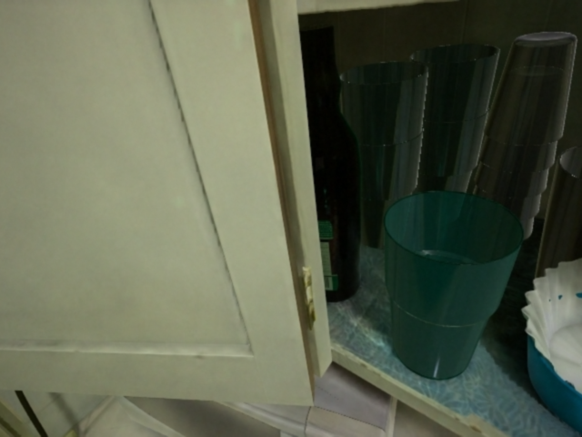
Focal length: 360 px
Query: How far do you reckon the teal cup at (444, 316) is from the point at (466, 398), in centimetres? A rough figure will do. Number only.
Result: 10
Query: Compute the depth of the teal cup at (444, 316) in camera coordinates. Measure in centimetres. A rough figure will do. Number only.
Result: 25
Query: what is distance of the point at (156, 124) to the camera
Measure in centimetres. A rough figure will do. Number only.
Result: 20
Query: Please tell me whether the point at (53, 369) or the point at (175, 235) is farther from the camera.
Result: point at (53, 369)
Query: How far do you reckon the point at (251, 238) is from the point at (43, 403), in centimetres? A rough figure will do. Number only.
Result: 65
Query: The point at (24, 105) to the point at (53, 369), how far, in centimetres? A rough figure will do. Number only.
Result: 27
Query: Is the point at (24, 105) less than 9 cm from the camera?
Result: No.
